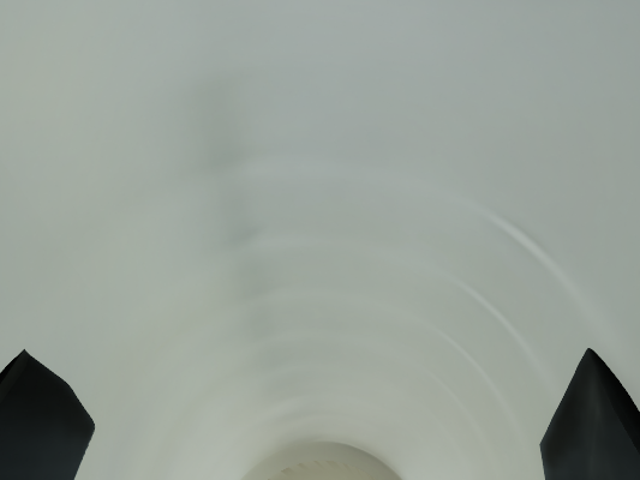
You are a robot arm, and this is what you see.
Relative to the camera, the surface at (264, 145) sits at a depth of 3 in.
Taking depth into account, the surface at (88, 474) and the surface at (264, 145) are 2 in apart.
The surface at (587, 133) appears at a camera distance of 2 in.
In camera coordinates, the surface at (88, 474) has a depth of 3 in.
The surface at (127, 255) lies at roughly 3 in from the camera.
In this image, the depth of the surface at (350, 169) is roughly 3 in.
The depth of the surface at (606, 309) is 2 in.
